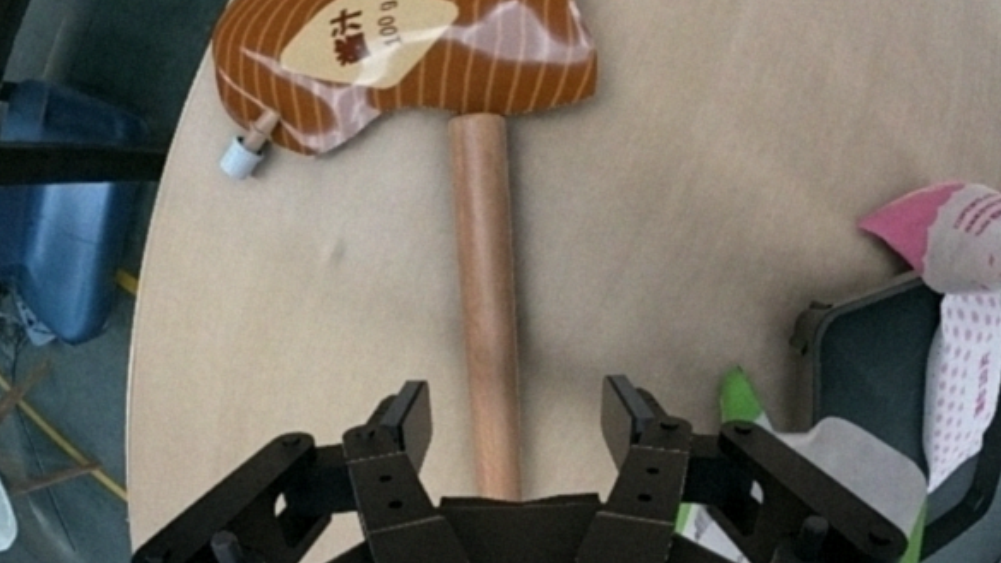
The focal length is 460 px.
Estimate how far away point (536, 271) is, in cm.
22.0
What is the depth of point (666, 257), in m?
0.218
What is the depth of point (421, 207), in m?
0.214
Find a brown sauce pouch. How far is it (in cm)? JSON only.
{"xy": [331, 72], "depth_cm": 18.6}
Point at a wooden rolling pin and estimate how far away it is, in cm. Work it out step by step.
Position in the image: (474, 262)
Endpoints: (462, 309), (514, 306)
Apparent size = √((514 − 462)² + (309 − 306)²) = 52 px
Physical size ≈ 2.4 cm
Distance from the camera = focal length × physical size / apparent size = 460 × 2.4 / 52 = 21.2 cm
